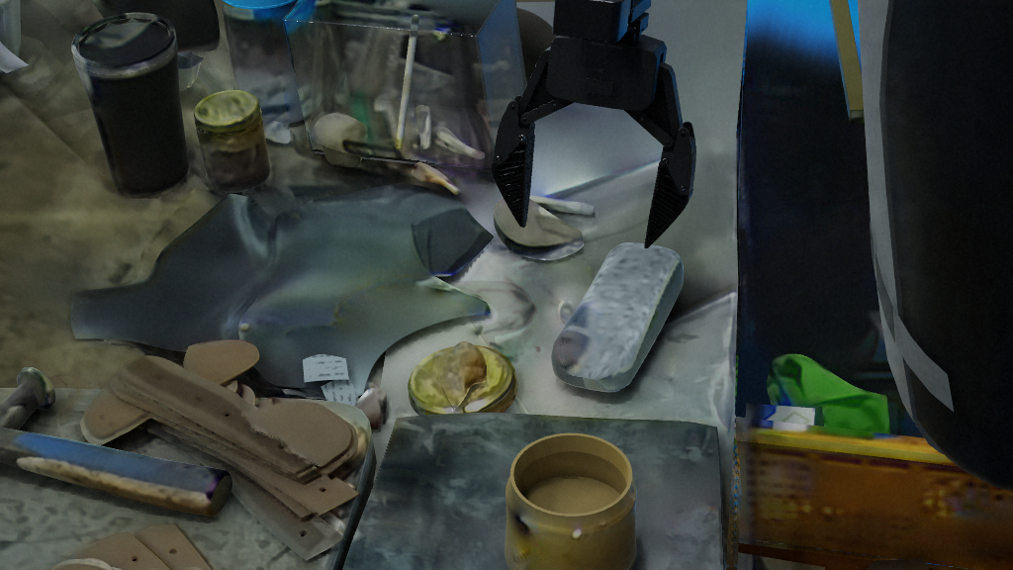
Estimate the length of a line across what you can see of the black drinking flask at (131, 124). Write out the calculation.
Real span ≈ 7.4 cm
Edges: (98, 132), (181, 112)
Span in pixels = √((181 - 98)² + (132 - 112)²) = 85 px
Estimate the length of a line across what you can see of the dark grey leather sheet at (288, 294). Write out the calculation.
Real span ≈ 32.1 cm
Edges: (71, 307), (452, 285)
Span in pixels = √((452 - 71)² + (307 - 285)²) = 382 px
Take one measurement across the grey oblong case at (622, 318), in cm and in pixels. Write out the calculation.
Real span ≈ 6.7 cm
Edges: (584, 295), (655, 338)
Span in pixels = √((655 - 584)² + (338 - 295)²) = 83 px
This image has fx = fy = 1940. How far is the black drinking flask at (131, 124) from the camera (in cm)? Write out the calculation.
Depth = focal length · real span / span in pixels = 1940 · 7.4 / 85 = 168.9 cm
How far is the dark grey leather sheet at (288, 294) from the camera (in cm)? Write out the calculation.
Depth = focal length · real span / span in pixels = 1940 · 32.1 / 382 = 163.0 cm
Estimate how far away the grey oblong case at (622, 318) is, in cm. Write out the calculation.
Depth = focal length · real span / span in pixels = 1940 · 6.7 / 83 = 156.6 cm
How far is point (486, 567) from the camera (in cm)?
129.6
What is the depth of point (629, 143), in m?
1.726
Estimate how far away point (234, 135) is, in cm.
169.1
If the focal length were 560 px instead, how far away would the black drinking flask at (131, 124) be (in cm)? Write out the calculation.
Depth = focal length · real span / span in pixels = 560 · 7.4 / 85 = 48.8 cm
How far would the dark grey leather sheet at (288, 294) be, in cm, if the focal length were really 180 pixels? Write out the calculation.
Depth = focal length · real span / span in pixels = 180 · 32.1 / 382 = 15.1 cm
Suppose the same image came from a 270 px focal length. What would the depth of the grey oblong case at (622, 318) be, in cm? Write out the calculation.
Depth = focal length · real span / span in pixels = 270 · 6.7 / 83 = 21.8 cm
